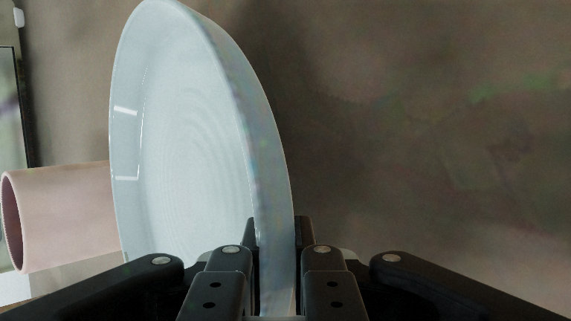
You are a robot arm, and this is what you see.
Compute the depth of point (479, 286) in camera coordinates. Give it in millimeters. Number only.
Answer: 107
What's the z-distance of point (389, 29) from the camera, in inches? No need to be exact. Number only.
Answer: 7
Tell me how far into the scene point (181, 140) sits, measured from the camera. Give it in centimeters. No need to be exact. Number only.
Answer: 23
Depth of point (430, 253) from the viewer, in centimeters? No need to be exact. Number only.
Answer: 18
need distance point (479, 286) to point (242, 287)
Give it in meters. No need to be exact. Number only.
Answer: 0.05
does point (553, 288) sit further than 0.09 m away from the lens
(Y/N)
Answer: Y
